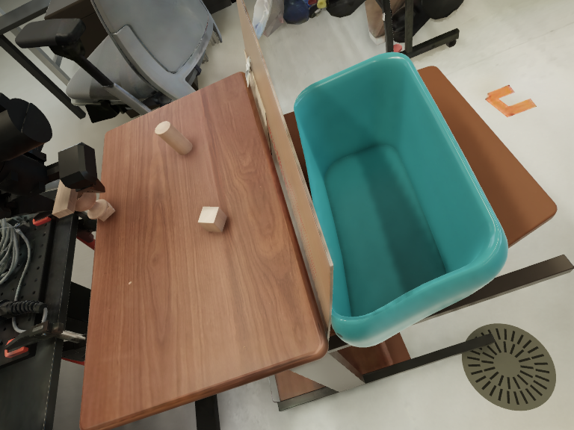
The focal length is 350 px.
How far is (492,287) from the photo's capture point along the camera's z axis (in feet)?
1.765

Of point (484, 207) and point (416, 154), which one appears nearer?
point (484, 207)

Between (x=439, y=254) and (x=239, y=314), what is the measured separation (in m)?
0.331

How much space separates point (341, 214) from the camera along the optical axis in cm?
65.5

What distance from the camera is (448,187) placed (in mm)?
501

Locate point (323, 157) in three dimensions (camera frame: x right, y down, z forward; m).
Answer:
(0.072, -0.115, 0.697)

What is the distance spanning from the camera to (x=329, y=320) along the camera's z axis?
0.413m

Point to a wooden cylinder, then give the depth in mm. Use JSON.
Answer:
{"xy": [183, 144], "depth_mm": 653}

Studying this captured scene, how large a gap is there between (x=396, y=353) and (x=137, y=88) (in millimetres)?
1233

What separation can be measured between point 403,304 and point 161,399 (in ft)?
1.057

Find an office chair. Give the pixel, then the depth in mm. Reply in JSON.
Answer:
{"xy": [141, 51], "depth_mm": 1090}

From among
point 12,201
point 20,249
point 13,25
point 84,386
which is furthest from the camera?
point 13,25

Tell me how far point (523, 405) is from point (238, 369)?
0.882 meters

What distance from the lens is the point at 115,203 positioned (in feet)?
2.162

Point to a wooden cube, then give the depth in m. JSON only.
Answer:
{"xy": [211, 221], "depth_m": 0.526}

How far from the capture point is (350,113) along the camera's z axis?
65.7 centimetres

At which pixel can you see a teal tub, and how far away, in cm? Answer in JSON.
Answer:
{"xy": [379, 162], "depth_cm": 68.7}

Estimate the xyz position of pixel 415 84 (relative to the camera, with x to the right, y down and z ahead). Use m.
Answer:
(0.199, -0.201, 0.544)

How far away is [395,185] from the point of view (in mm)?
651

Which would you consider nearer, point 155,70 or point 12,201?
point 12,201

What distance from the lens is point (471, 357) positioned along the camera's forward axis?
1.001 metres
